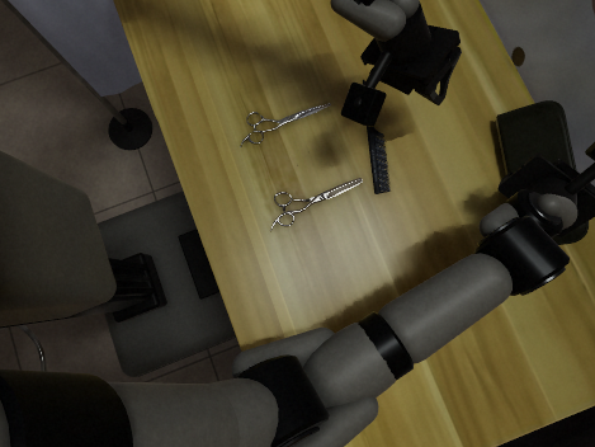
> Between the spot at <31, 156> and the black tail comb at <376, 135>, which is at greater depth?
spot at <31, 156>
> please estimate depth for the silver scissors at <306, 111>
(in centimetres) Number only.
66.8
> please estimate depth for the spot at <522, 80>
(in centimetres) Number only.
69.9
